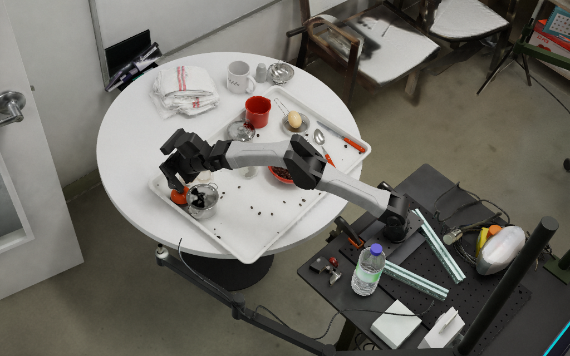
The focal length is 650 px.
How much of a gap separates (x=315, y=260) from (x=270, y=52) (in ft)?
5.576

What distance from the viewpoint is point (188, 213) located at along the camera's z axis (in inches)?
80.60

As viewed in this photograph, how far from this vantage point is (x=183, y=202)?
204.3 centimetres

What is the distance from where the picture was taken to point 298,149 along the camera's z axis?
1.736 m

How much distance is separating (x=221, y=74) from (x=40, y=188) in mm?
763

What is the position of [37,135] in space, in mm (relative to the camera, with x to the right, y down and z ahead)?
(-789, -136, 2079)

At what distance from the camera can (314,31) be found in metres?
3.450

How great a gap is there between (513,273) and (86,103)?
1.920 m

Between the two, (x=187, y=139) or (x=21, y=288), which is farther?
(x=21, y=288)

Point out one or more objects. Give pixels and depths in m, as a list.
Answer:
- towel (202, 82): 2.305 m
- water bottle (365, 276): 1.685 m
- red mug (256, 115): 2.234 m
- white folded towels (190, 109): 2.285 m

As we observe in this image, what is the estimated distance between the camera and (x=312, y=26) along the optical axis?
3092mm

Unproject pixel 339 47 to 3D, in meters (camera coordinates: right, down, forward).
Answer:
(0.257, -0.619, 3.093)

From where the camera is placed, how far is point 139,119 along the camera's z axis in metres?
2.276

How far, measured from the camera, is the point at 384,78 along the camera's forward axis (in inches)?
117.32

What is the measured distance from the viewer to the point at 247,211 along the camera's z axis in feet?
6.794

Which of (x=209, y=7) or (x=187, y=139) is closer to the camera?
(x=187, y=139)

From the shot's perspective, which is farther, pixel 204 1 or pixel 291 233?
pixel 204 1

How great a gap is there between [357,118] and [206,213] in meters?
1.554
